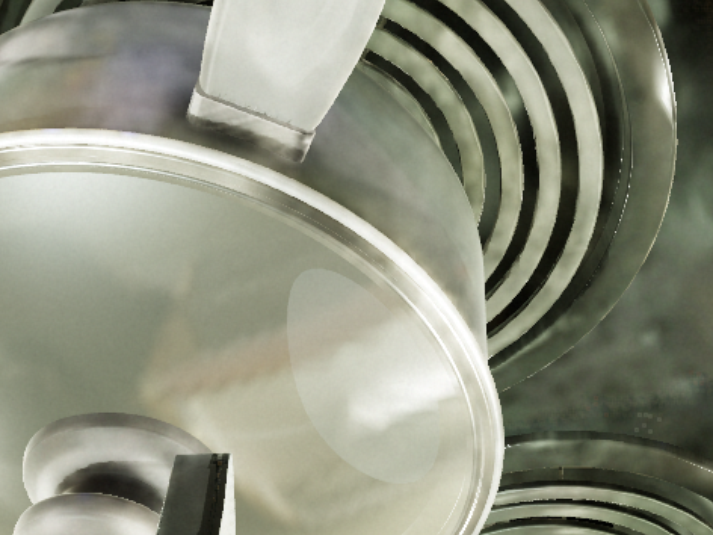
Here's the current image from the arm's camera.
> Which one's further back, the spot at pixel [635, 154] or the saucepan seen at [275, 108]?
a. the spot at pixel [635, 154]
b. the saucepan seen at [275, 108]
a. the spot at pixel [635, 154]
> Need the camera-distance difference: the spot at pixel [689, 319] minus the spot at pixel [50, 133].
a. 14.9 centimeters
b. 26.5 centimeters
a. 14.9 centimeters
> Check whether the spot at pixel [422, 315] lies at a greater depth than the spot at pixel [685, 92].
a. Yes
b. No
b. No
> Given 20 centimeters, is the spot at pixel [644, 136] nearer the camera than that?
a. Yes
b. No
b. No
